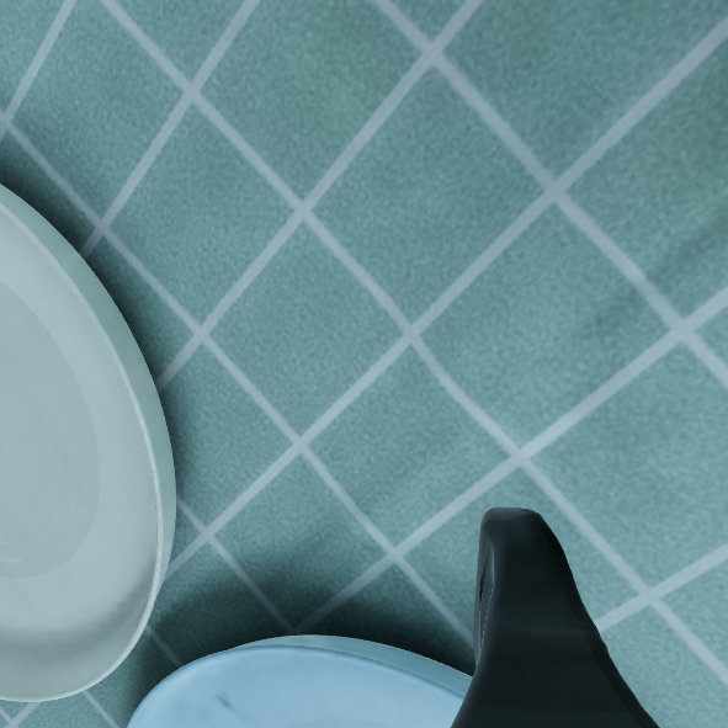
gap between jaw tips and the spot at (625, 462) (cm)? Answer in JSON. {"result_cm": 8.6}
What's the spacing between the jaw tips and the spot at (371, 368) (cm)? Answer in JSON. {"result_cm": 11.1}
How far should the end effector advance along its axis to be level with the spot at (110, 456) (cm)? Answer in JSON. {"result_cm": 13.9}
Which side would I find the spot at (110, 456) on relative to my fingers, left or right? Answer in JSON. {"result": "left"}
